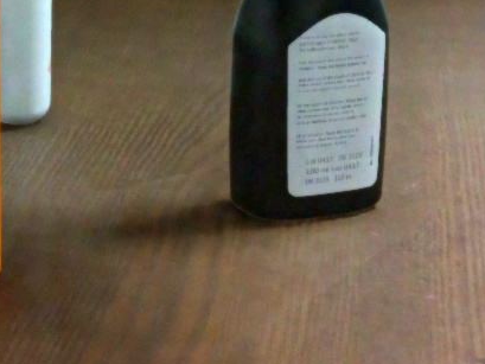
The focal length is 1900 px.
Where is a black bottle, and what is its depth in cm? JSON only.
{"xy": [308, 108], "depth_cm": 60.1}
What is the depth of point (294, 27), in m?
0.594
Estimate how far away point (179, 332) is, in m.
0.518
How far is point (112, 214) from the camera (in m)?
0.618
